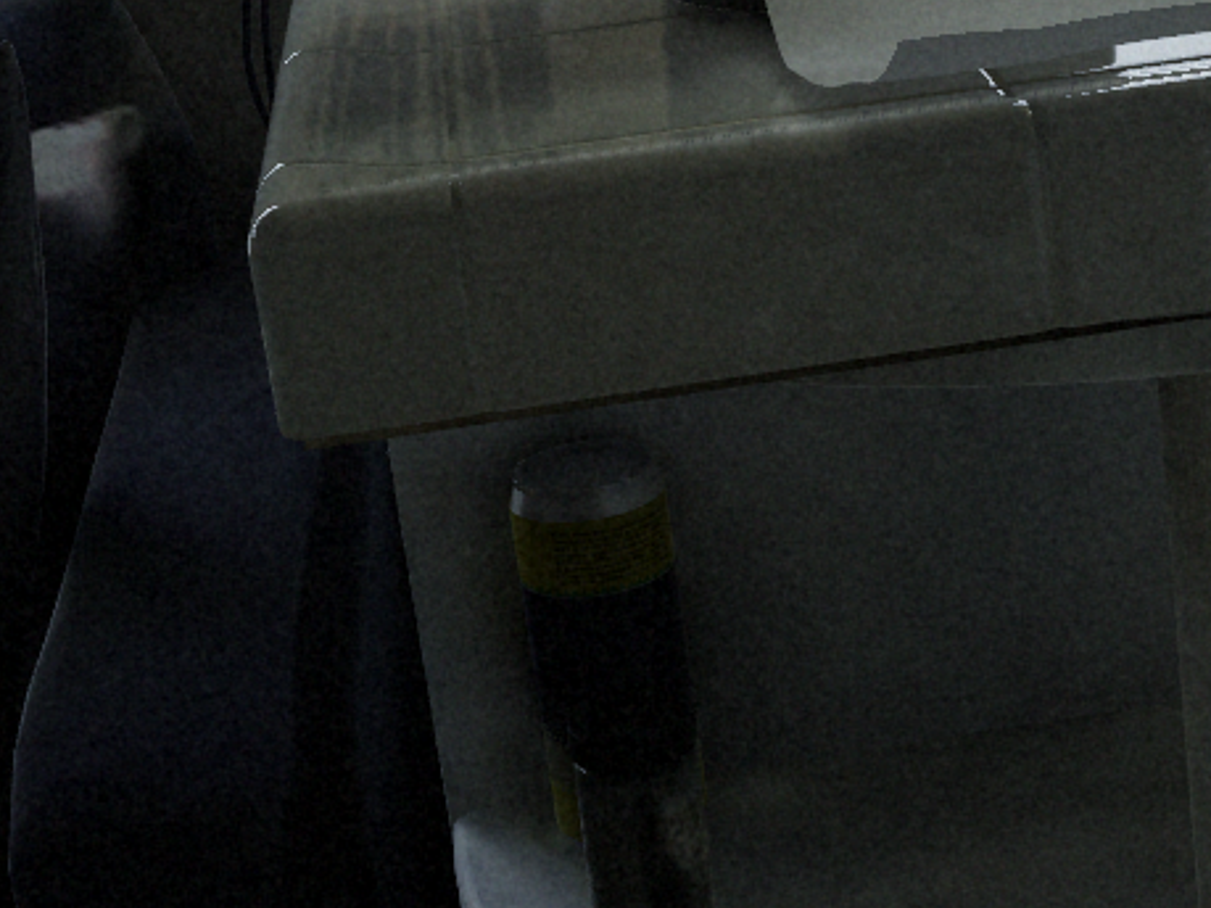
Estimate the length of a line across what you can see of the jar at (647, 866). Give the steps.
Actual size ~ 4.2 cm
Edge pixels: (586, 874), (709, 859)
Size in the image = sqrt((709 - 586)**2 + (874 - 859)**2) = 124 px
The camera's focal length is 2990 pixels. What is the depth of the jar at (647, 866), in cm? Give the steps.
Depth = focal length * actual size / size in the image = 2990 * 4.2 / 124 = 101.3 cm
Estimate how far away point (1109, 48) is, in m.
0.868
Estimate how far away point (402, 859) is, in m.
1.464
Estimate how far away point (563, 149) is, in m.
0.822
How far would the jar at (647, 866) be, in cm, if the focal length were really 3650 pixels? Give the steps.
Depth = focal length * actual size / size in the image = 3650 * 4.2 / 124 = 123.6 cm
